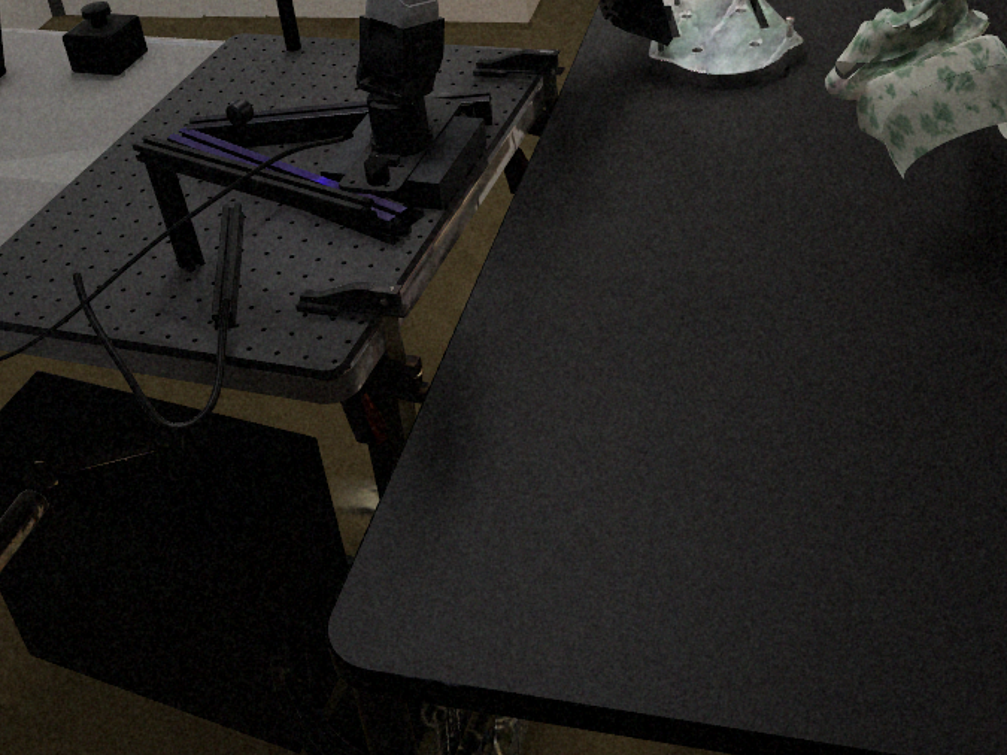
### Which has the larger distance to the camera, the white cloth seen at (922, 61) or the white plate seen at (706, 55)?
the white plate

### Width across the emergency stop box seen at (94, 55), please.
0.11m

